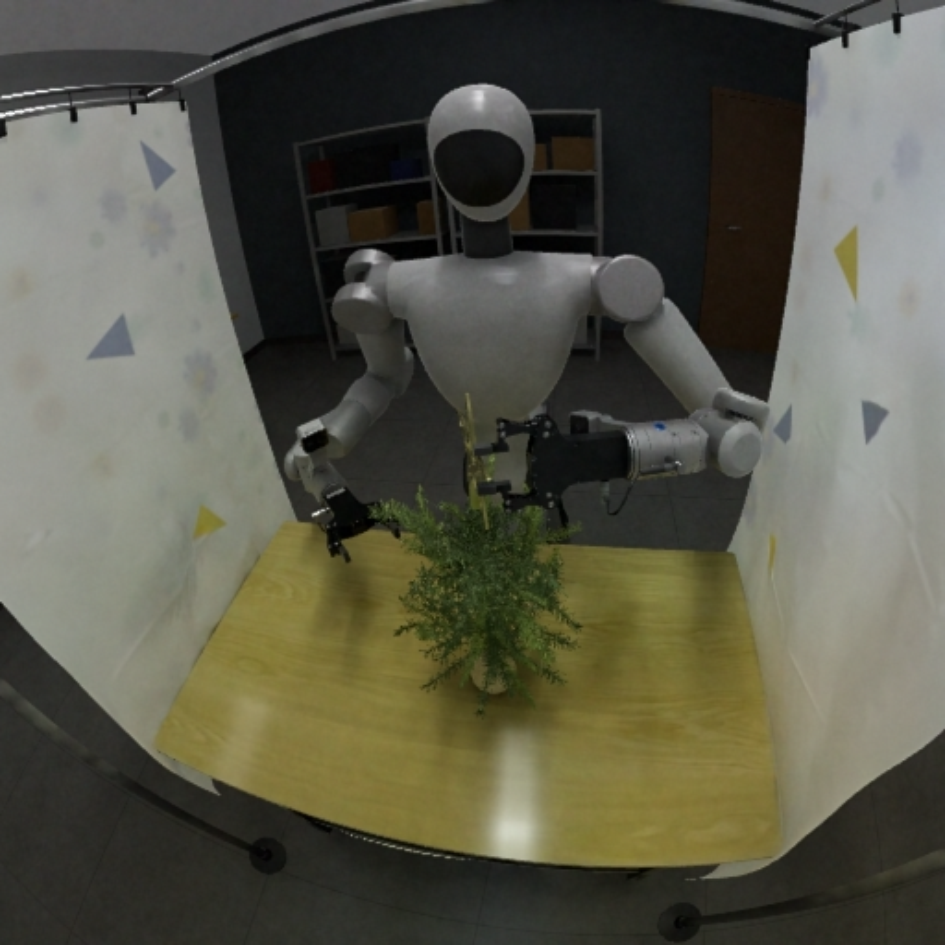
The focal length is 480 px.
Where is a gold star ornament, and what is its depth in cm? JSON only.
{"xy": [478, 466], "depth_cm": 45.9}
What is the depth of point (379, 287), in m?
0.744
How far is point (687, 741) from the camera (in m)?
0.590
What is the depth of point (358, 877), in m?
0.963
